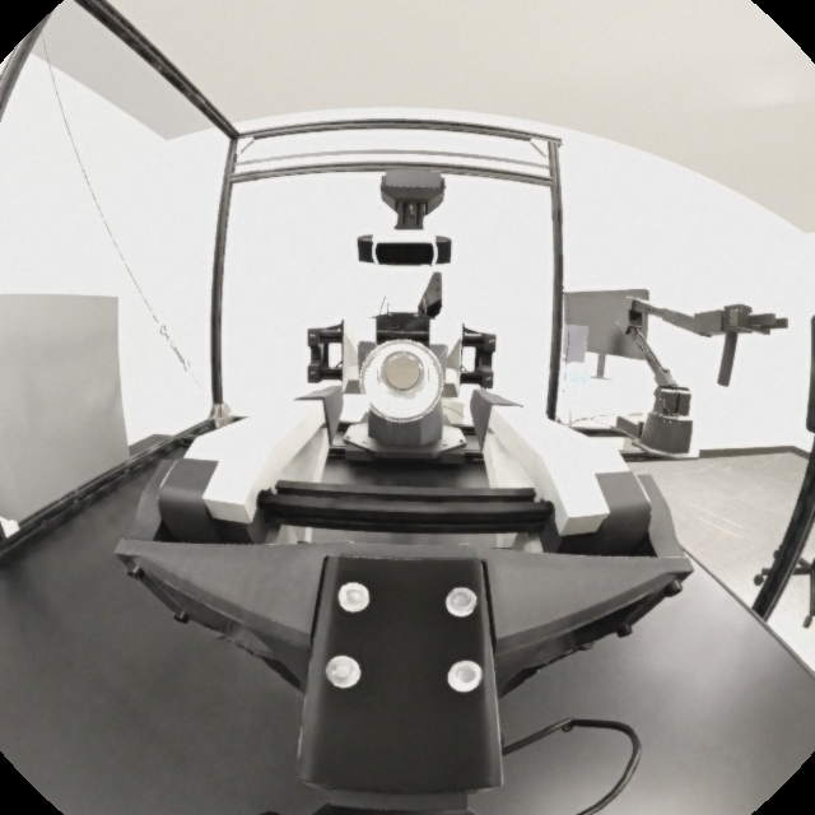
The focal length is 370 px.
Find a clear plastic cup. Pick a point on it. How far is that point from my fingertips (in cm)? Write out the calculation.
Where the fingertips would meet: at (406, 404), depth ≈ 16.7 cm
Clear plastic cup: at (406, 369), depth ≈ 22.4 cm
Ahead = object depth − fingertip depth = 22.4 − 16.7 = 5.7 cm
Right of the fingertips ≈ 0.0 cm
Down from the fingertips ≈ -2.2 cm
Total distance = √(ahead² + right² + down²) = √(5.7² + 0.0² + (-2.2)²) = 6.1 cm
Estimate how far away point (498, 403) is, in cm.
13.5
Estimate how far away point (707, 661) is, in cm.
15.9
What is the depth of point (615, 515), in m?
0.075
